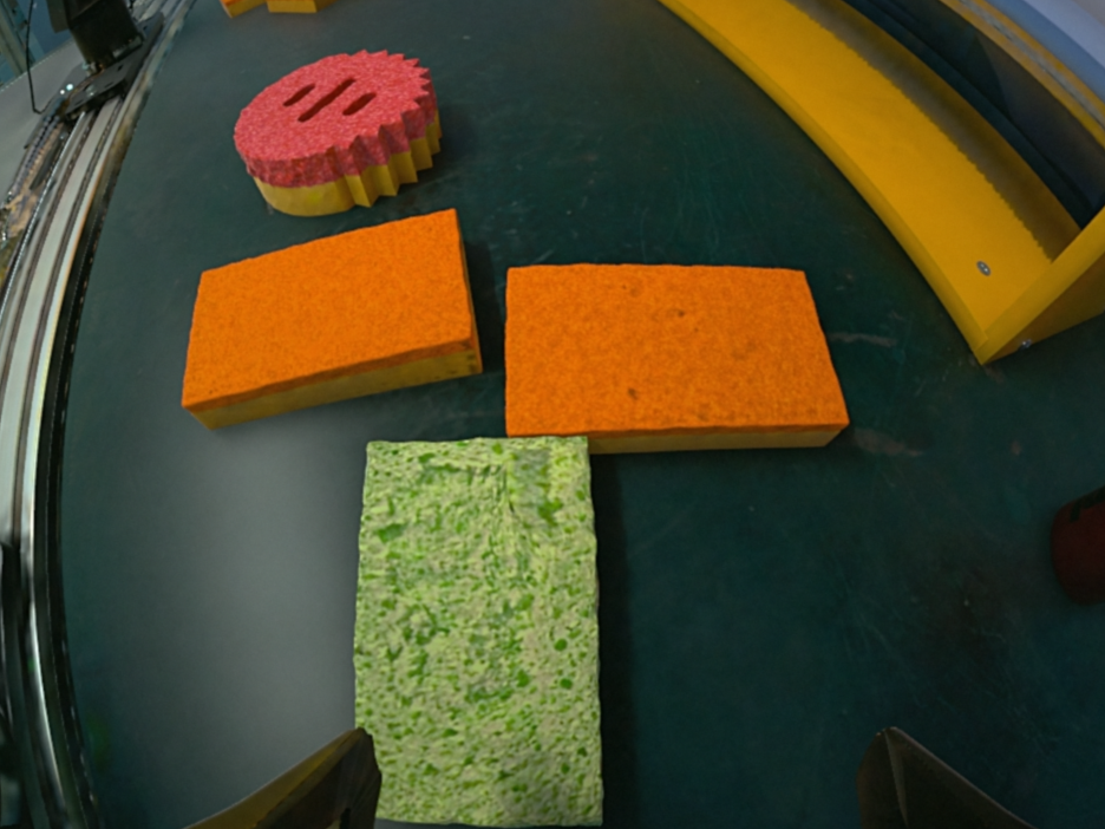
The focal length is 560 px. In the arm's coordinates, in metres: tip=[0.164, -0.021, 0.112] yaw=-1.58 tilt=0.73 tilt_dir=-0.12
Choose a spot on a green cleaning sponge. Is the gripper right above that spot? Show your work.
Green cleaning sponge: pixel (484, 511)
Going straight down, the gripper lands at: (596, 742)
Error right in the image ≈ -0.035 m
Error up in the image ≈ 0.064 m
Image right, in the arm's axes = (cos(yaw), sin(yaw)) = (cos(-1.58), sin(-1.58)) = (-0.009, -1.000)
Image up, in the arm's axes = (-sin(yaw), cos(yaw)) = (1.000, -0.009)
Move = error right × image right + error up × image up = -0.035 × (-0.009, -1.000) + 0.064 × (1.000, -0.009) = (0.064, 0.034) m
New position = tip + move = (0.164, -0.021) + (0.064, 0.034) = (0.228, 0.013) m
Length of the move = √(0.064² + 0.034²) = 0.072 m
Lined up (within 0.02 m)? 0.072 ≥ 0.02, so no
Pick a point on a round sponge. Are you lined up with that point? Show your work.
Round sponge: pixel (345, 149)
Going straight down, the gripper lands at: (596, 742)
Error right in the image ≈ -0.110 m
Error up in the image ≈ 0.211 m
Image right, in the arm's axes = (cos(yaw), sin(yaw)) = (cos(-1.58), sin(-1.58)) = (-0.009, -1.000)
Image up, in the arm's axes = (-sin(yaw), cos(yaw)) = (1.000, -0.009)
Move = error right × image right + error up × image up = -0.110 × (-0.009, -1.000) + 0.211 × (1.000, -0.009) = (0.212, 0.108) m
New position = tip + move = (0.164, -0.021) + (0.212, 0.108) = (0.376, 0.087) m
Length of the move = √(0.212² + 0.108²) = 0.238 m
Lined up (within 0.02 m)? 0.238 ≥ 0.02, so no
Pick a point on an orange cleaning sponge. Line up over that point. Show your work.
Orange cleaning sponge: pixel (388, 327)
Going straight down, the gripper lands at: (596, 742)
Error right in the image ≈ -0.074 m
Error up in the image ≈ 0.126 m
Image right, in the arm's axes = (cos(yaw), sin(yaw)) = (cos(-1.58), sin(-1.58)) = (-0.009, -1.000)
Image up, in the arm's axes = (-sin(yaw), cos(yaw)) = (1.000, -0.009)
Move = error right × image right + error up × image up = -0.074 × (-0.009, -1.000) + 0.126 × (1.000, -0.009) = (0.127, 0.073) m
New position = tip + move = (0.164, -0.021) + (0.127, 0.073) = (0.291, 0.052) m
Length of the move = √(0.127² + 0.073²) = 0.146 m
Already lined up (within 0.02 m)? 0.146 ≥ 0.02, so no
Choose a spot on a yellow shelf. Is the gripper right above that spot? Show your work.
Yellow shelf: pixel (1013, 296)
Going straight down, the gripper lands at: (596, 742)
Error right in the image ≈ 0.214 m
Error up in the image ≈ 0.184 m
Image right, in the arm's axes = (cos(yaw), sin(yaw)) = (cos(-1.58), sin(-1.58)) = (-0.009, -1.000)
Image up, in the arm's axes = (-sin(yaw), cos(yaw)) = (1.000, -0.009)
Move = error right × image right + error up × image up = 0.214 × (-0.009, -1.000) + 0.184 × (1.000, -0.009) = (0.182, -0.216) m
New position = tip + move = (0.164, -0.021) + (0.182, -0.216) = (0.346, -0.237) m
Length of the move = √(0.182² + (-0.216)²) = 0.282 m
Lined up (within 0.02 m)? 0.282 ≥ 0.02, so no
